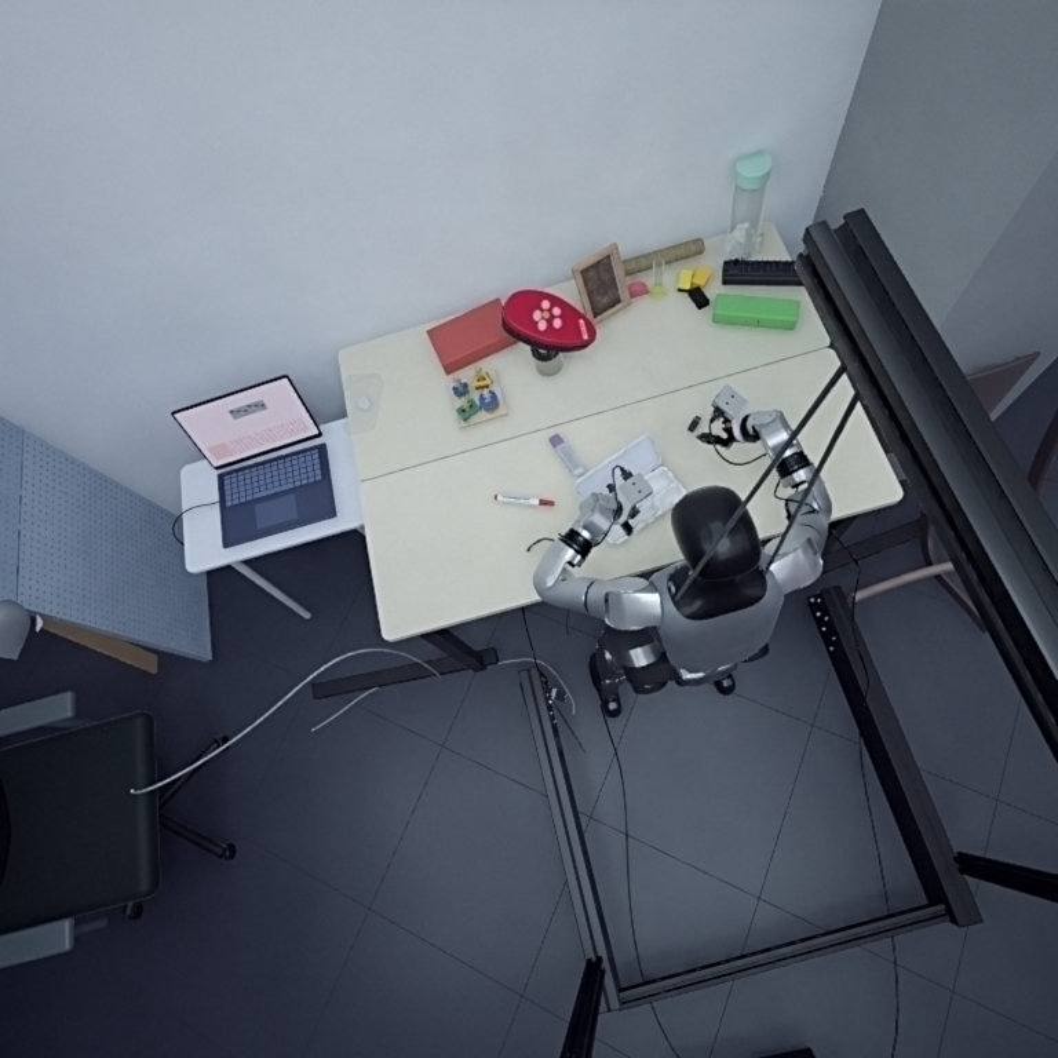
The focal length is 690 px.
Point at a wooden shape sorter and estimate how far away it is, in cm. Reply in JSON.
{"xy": [477, 420], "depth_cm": 162.9}
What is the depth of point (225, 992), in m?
2.009
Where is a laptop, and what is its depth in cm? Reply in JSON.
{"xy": [244, 515], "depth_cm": 179.5}
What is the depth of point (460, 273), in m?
1.638
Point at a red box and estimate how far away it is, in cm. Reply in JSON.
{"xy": [470, 334], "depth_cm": 166.7}
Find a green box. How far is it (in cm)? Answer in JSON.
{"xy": [739, 305], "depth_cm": 158.9}
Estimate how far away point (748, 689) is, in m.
2.077
